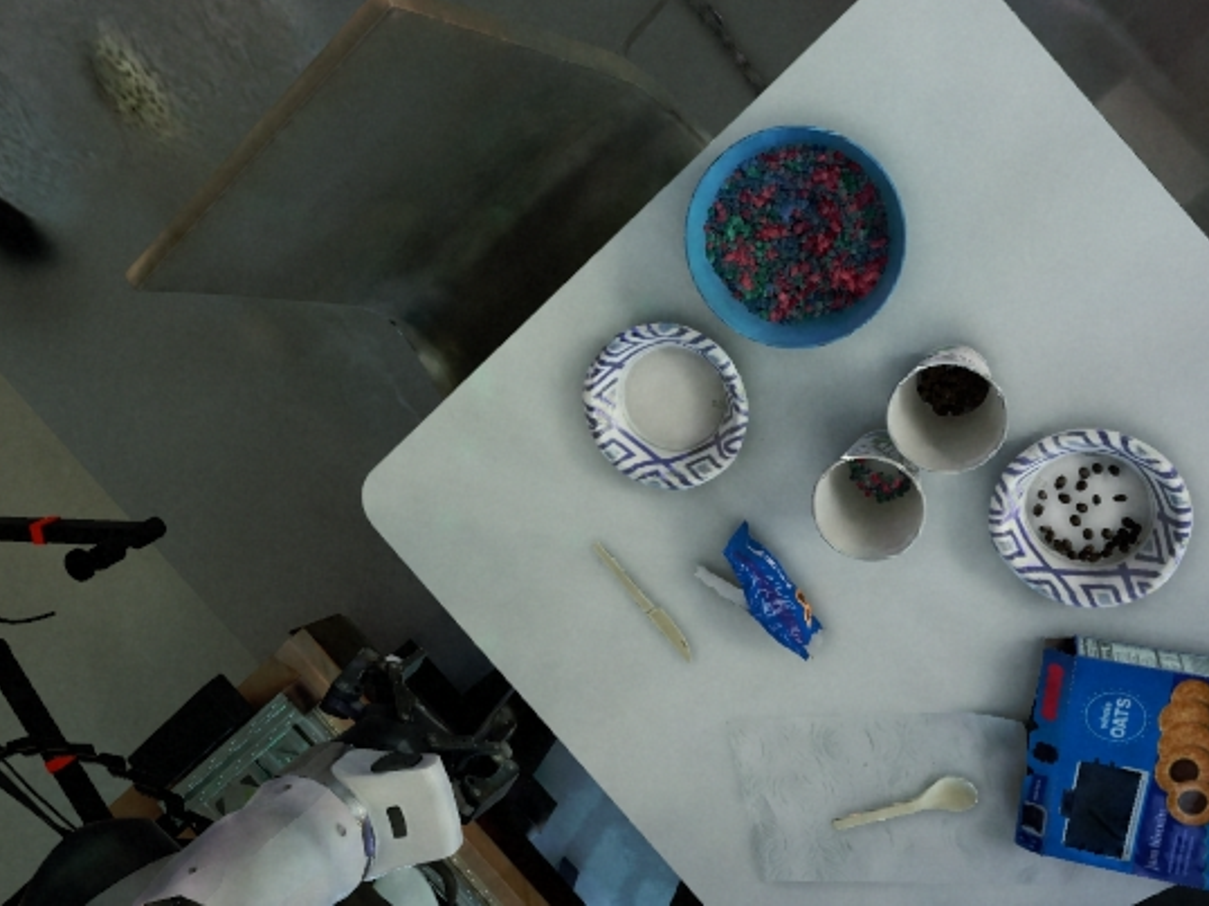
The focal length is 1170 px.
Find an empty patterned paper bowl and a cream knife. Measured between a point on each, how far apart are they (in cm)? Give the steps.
Empty patterned paper bowl: pixel (688, 401), depth ≈ 105.4 cm
Cream knife: pixel (625, 583), depth ≈ 112.6 cm
Difference in the image plane ≈ 18.3 cm
Depth difference = 112.6 - 105.4 = 7.2 cm
Total distance = sqrt(difference in the image plane^2 + depth difference^2) = sqrt(18.3^2 + 7.2^2) = 19.7 cm
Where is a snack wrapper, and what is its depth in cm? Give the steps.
Location: (780, 619)
Opposite edges: (723, 551), (817, 649)
Size in pixels = sqrt((817 - 723)^2 + (649 - 551)^2) = 136 px
True size ≈ 12.6 cm
Depth = focal length * true size / size in pixels = 1170 * 12.6 / 136 = 108.4 cm
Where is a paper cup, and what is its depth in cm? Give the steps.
Location: (888, 538)
Opposite edges: (833, 461), (911, 546)
Size in pixels = sqrt((911 - 833)^2 + (546 - 461)^2) = 115 px
True size ≈ 9.0 cm
Depth = focal length * true size / size in pixels = 1170 * 9.0 / 115 = 91.6 cm
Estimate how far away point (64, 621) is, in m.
2.458
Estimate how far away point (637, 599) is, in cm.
112.6
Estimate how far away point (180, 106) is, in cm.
201.7
